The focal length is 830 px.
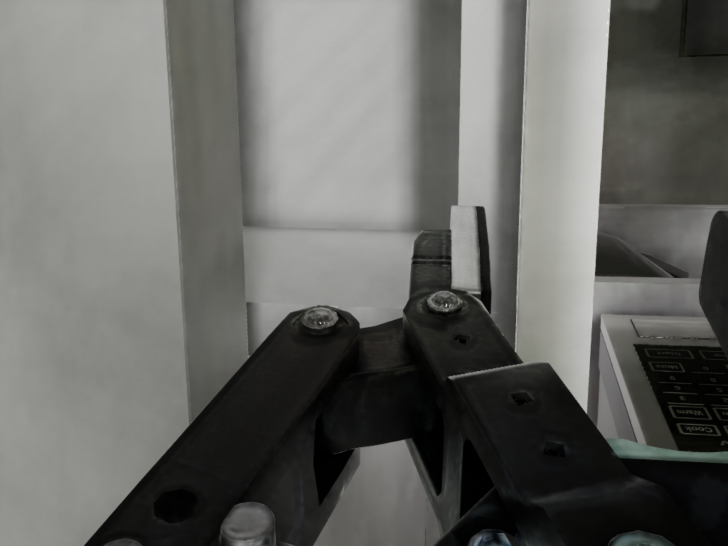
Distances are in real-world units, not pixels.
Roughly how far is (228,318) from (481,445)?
0.342ft

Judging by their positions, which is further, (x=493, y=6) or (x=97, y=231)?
(x=493, y=6)

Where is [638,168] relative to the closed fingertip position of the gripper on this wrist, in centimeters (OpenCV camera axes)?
(29.1, -12.3, 84.7)

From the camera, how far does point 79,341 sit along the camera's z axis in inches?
6.53

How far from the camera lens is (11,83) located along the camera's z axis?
6.13 inches

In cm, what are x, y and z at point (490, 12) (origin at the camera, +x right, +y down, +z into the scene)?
(3.2, -6.5, 20.6)

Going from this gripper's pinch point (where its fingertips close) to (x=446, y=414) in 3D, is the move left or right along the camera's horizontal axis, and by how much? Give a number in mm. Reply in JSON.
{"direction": "left", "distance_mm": 35}

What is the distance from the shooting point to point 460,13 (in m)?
0.322

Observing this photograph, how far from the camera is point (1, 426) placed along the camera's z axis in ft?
0.570

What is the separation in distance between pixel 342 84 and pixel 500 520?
27.0 cm

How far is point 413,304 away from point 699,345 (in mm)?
441

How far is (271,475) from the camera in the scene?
0.315 feet

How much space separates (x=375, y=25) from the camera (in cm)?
32.9

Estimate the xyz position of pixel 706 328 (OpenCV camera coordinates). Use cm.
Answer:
(22.6, 3.7, 54.6)

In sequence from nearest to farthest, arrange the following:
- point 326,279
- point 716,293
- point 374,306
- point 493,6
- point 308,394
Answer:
1. point 308,394
2. point 716,293
3. point 493,6
4. point 374,306
5. point 326,279

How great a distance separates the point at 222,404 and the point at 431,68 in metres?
0.250

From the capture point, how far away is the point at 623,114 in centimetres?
100.3

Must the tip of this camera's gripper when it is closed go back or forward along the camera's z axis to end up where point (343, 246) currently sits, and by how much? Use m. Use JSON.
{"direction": "forward", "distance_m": 0.146}

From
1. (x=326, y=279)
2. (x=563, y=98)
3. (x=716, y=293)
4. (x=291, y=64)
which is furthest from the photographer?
(x=291, y=64)

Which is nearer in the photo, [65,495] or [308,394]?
[308,394]

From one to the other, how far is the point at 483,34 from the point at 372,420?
0.122 metres

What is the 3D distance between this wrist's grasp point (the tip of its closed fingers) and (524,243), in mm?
23

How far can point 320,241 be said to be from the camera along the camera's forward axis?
323 mm

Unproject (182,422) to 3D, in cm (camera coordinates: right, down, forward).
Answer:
(-3.6, 3.0, 16.6)

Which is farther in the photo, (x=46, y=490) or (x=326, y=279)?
(x=326, y=279)

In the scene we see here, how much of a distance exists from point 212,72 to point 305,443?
0.095 meters

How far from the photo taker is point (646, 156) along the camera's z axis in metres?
1.009
